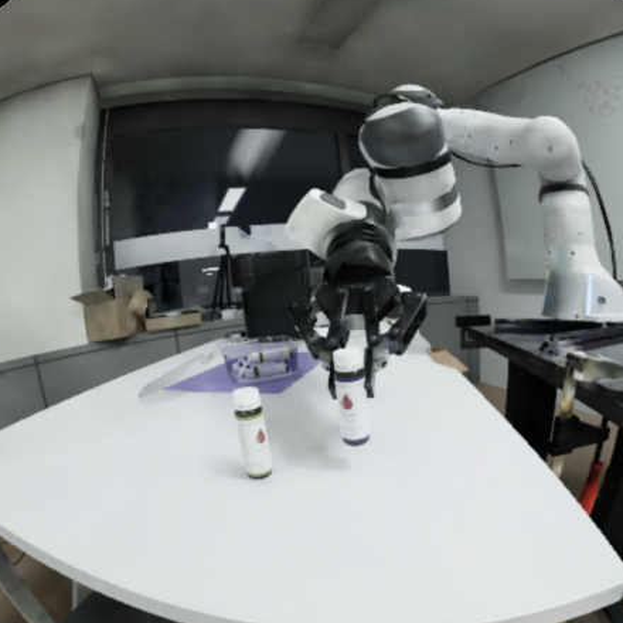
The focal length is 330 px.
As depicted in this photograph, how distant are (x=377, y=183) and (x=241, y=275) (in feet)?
2.49

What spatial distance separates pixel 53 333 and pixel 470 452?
2050 mm

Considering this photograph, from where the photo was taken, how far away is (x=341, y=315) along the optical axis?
29.1 centimetres

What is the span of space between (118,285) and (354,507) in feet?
5.75

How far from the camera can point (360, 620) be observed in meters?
0.10

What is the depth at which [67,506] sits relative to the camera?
198 mm

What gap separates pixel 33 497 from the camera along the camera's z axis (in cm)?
20.2

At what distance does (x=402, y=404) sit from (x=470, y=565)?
0.906ft

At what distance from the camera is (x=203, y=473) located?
10.43 inches

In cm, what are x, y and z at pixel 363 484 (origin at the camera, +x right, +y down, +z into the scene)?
(4.1, 13.4, 22.9)

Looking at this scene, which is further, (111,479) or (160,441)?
(160,441)

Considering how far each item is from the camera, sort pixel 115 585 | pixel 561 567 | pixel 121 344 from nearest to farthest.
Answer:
pixel 561 567, pixel 115 585, pixel 121 344

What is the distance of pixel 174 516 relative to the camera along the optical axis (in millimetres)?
198

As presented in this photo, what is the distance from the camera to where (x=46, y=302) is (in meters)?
1.47

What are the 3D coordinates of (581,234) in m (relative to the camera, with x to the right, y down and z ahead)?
(0.494, -0.167, 0.459)

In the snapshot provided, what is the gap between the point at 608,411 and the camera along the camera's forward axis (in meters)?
0.26

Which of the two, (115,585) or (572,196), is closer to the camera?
(115,585)
